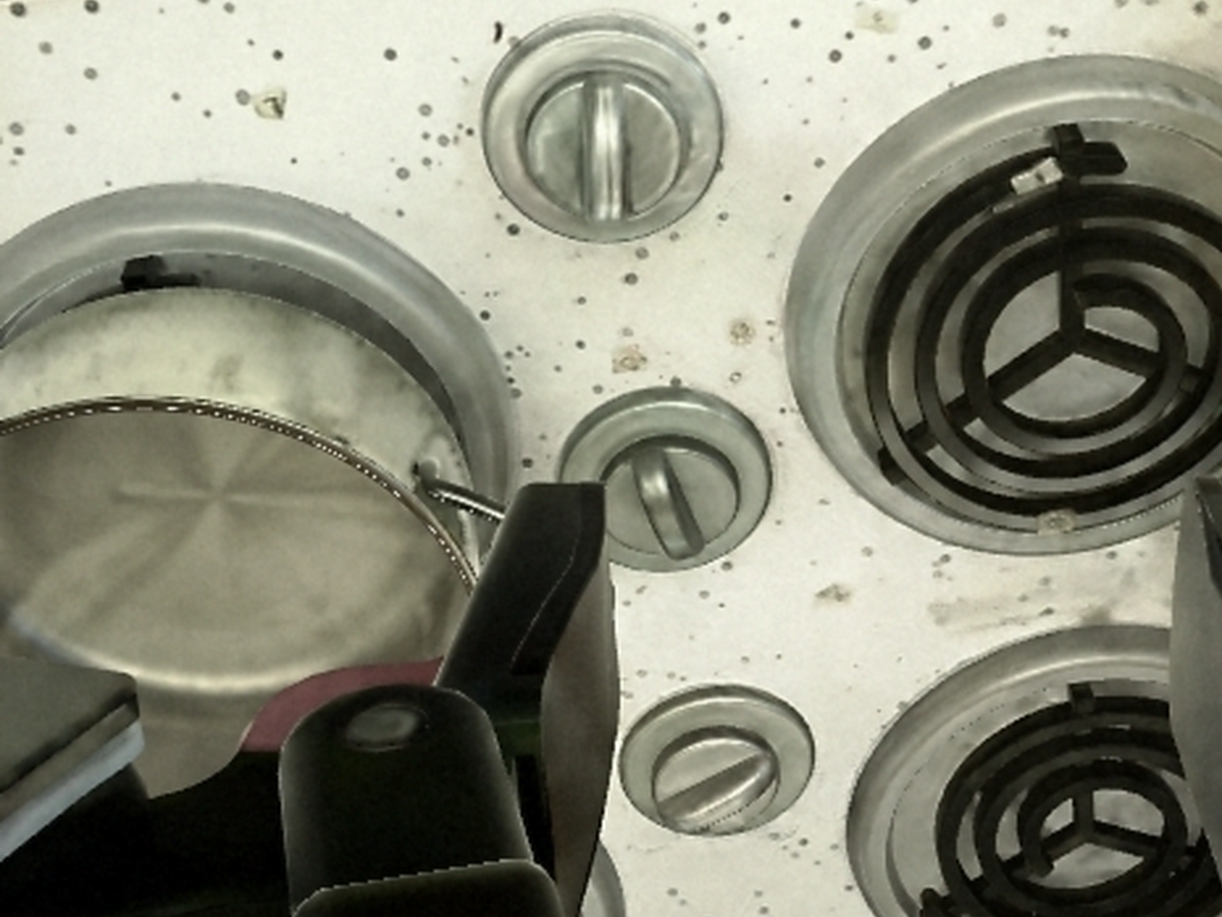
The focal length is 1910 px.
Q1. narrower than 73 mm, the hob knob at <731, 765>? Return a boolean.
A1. true

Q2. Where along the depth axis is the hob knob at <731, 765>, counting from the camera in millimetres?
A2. around 516 mm

